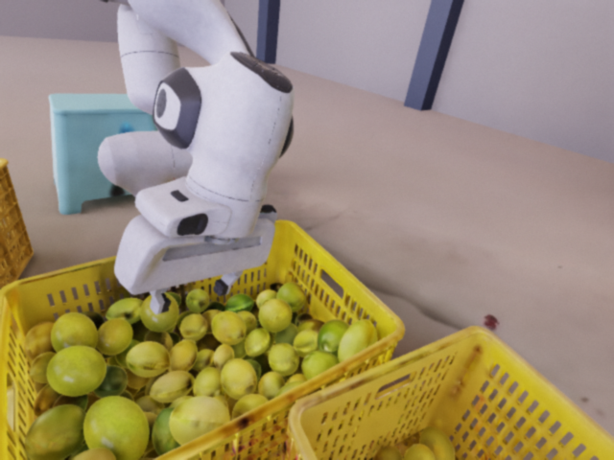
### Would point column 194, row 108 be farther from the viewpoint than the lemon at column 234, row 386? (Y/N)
N

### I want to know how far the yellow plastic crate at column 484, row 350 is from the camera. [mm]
540 mm

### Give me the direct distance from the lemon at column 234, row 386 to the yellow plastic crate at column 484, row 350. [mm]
379 mm

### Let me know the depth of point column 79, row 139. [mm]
1063 mm

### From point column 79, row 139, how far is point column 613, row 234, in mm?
2111 mm

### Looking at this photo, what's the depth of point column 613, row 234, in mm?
1545 mm

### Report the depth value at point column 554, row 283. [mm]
1155 mm

